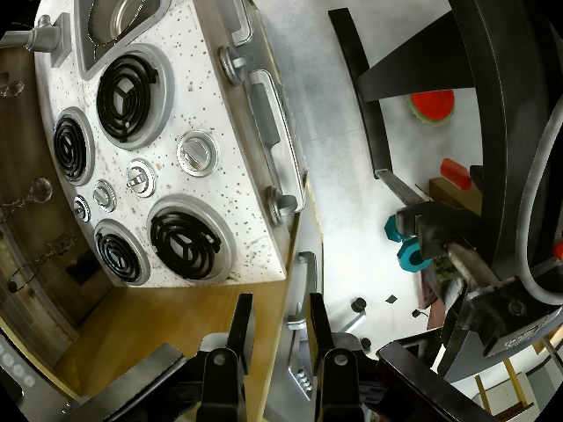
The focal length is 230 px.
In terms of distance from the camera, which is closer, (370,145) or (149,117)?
(149,117)

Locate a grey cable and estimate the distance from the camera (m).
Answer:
(525, 219), 0.044 m

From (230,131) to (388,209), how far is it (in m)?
0.753

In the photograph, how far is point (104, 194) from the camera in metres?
0.261

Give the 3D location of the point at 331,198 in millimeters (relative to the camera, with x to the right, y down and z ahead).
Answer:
(183, -47, 822)

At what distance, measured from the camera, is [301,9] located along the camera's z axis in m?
0.548

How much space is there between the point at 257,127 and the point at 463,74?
0.264m

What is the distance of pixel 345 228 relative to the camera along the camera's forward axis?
0.864 metres

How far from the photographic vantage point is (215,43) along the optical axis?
0.205m

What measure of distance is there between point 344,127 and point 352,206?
0.290 m

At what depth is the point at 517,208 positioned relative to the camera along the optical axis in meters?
0.068

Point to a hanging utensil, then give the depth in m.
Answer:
(70,242), 0.255 m

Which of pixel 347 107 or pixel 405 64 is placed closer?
pixel 405 64

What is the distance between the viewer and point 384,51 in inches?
22.46

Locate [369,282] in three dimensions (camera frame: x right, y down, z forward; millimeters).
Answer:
(405, 332, 961)

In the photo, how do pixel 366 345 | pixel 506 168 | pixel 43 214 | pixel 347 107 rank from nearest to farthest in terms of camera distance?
pixel 506 168 → pixel 43 214 → pixel 347 107 → pixel 366 345

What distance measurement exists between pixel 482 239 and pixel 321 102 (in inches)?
27.73

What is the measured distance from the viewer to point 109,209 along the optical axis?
0.279 m

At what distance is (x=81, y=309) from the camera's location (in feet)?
0.923

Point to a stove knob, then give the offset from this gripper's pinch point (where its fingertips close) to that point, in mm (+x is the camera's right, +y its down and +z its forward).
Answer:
(195, 147), offset (-87, -114, 102)
